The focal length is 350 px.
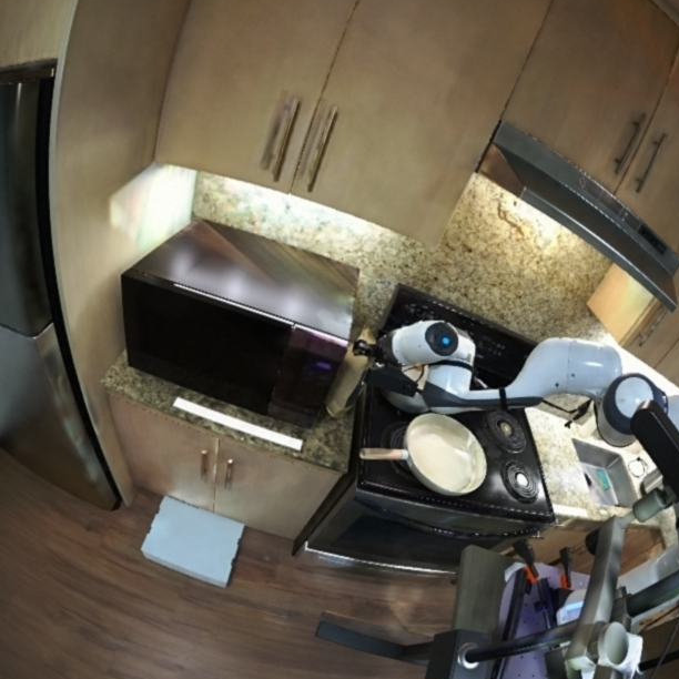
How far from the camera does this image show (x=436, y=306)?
1.194 m

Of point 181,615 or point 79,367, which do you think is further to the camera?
point 181,615

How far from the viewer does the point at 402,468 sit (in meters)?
0.983

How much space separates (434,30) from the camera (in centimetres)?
54.3

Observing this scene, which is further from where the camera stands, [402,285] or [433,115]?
[402,285]

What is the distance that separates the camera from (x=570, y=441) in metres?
1.433

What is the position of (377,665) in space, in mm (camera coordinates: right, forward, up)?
(179, 1089, -1472)

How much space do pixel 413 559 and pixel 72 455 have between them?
1.340 meters

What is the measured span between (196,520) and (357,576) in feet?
2.699

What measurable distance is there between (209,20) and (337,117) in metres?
0.428

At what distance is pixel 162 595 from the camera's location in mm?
1074

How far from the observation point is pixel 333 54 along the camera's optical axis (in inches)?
23.93

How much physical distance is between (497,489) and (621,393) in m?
0.706

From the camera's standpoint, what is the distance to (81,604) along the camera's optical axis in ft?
2.874

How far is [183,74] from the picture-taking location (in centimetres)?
64.3

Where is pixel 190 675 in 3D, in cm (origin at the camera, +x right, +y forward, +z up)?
(-60.3, 84.0, -133.4)

